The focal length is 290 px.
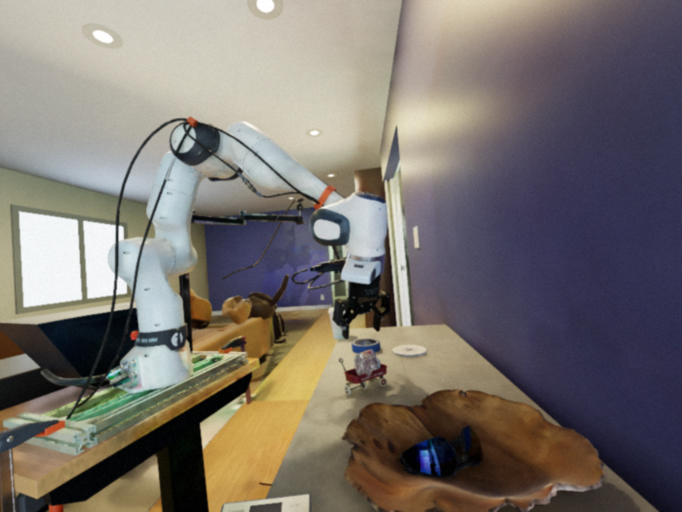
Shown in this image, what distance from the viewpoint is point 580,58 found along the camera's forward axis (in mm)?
417

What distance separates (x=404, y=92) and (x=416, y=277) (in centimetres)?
112.1

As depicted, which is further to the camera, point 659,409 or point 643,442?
point 643,442

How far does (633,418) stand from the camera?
1.253ft

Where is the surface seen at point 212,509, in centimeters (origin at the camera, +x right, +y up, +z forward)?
(-57.7, -113.1, 128.2)

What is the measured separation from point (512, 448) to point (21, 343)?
3.926ft

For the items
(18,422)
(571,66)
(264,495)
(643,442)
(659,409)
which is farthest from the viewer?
(264,495)

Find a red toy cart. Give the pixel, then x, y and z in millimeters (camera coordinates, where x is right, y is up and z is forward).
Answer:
(350,378), at (20, -274, 656)

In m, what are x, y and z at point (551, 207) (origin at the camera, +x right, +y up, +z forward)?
(0.353, 0.081, 0.506)

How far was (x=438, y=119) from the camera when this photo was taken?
1109 mm

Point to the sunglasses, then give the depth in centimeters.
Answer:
(440, 462), 37.4 centimeters

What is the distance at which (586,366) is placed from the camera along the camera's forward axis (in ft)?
1.50

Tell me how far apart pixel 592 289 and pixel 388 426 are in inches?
14.22

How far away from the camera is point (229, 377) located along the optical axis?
89.4 cm

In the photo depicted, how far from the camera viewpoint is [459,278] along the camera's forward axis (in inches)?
40.17

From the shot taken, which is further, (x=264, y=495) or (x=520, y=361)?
(x=264, y=495)

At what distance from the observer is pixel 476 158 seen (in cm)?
79.1

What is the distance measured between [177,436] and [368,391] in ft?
1.65

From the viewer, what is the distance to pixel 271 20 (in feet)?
5.36
